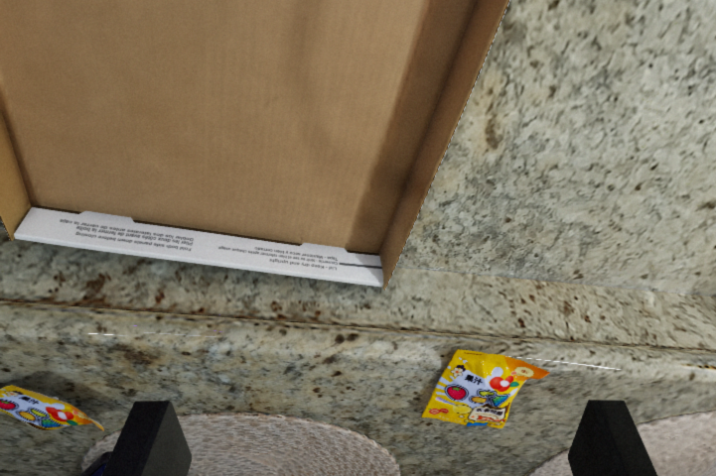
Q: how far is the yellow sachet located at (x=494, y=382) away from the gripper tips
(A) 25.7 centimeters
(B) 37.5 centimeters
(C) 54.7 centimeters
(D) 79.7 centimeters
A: (B)
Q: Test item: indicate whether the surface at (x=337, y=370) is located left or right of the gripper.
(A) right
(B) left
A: (B)
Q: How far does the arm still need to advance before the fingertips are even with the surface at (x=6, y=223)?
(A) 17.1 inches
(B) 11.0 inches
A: (B)
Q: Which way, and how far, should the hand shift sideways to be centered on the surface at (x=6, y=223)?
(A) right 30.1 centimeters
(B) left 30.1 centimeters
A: (B)
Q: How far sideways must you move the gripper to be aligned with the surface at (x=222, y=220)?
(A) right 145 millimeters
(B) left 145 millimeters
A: (B)
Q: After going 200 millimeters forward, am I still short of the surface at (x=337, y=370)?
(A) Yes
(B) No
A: (A)
